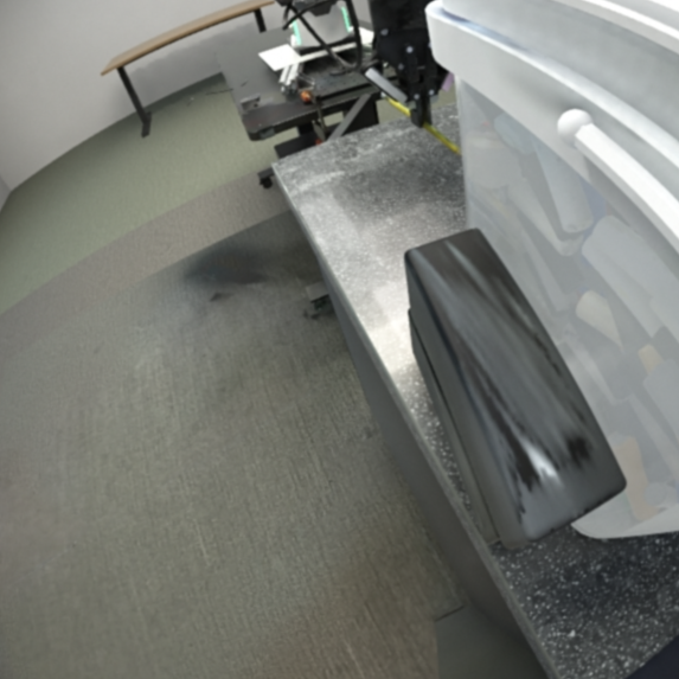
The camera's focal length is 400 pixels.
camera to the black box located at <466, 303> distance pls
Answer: Approx. 17.3 cm
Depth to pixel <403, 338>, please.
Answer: Approx. 30.4 cm
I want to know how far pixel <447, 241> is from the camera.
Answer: Approx. 19.6 cm
